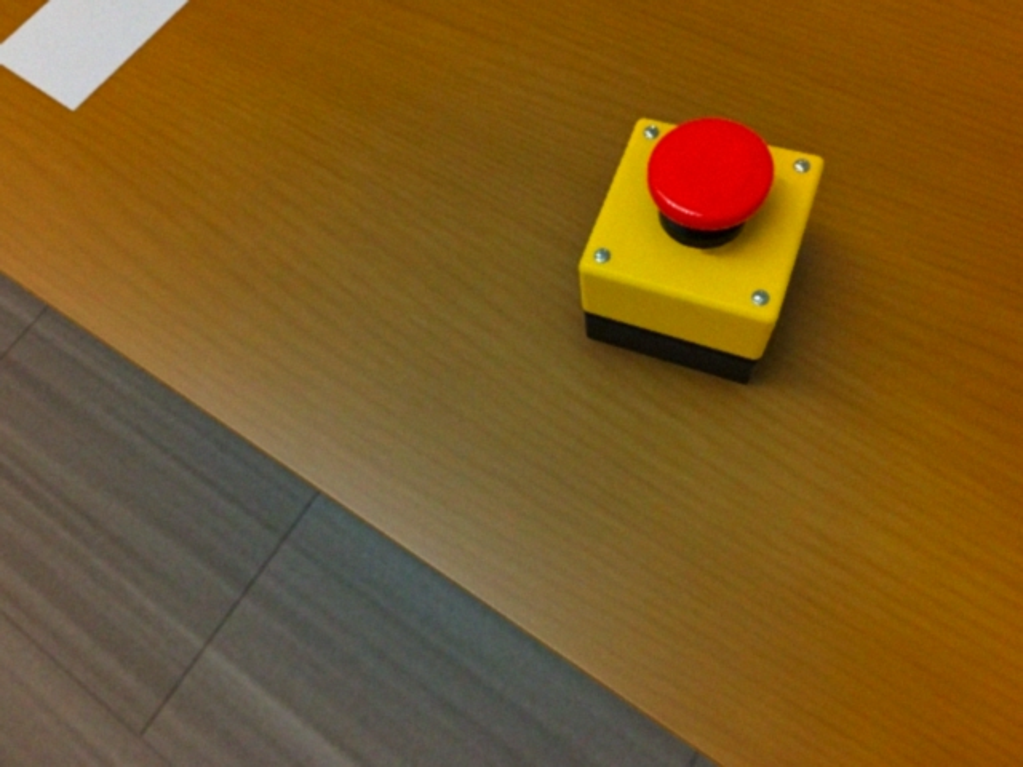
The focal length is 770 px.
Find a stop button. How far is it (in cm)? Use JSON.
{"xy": [696, 238], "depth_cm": 25.5}
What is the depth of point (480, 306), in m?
0.33
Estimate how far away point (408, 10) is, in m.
0.40
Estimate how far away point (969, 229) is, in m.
0.31
